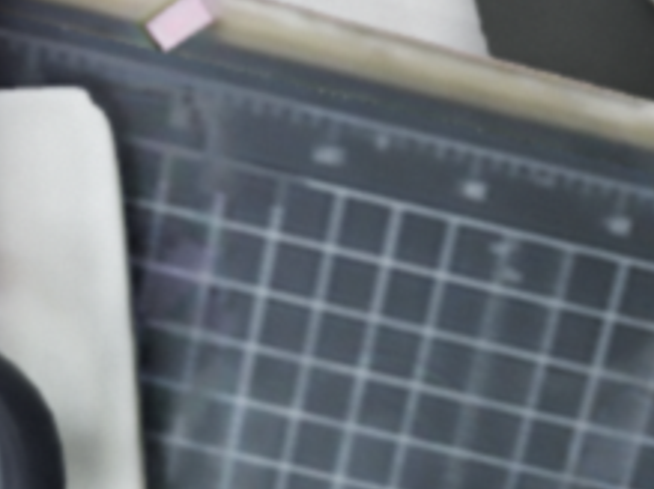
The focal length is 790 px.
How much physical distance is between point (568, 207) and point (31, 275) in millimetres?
92

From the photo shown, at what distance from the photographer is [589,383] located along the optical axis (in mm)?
132

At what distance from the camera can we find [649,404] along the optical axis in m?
0.130

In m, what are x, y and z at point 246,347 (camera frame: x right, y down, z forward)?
(-0.013, 0.019, 0.144)

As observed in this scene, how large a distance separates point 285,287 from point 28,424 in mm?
45

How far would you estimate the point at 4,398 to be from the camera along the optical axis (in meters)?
0.124

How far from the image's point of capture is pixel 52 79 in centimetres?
15.1

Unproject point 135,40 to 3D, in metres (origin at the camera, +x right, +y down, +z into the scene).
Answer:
(-0.030, -0.033, 0.150)

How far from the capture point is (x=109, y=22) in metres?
0.151

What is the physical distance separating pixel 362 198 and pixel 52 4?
0.061 metres

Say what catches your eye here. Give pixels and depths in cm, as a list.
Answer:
- white flat strip [70,174]: 14.5 cm

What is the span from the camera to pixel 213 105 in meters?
0.145

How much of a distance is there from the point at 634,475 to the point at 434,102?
0.244 feet

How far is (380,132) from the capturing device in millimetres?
139

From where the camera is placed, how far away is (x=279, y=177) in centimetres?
14.3
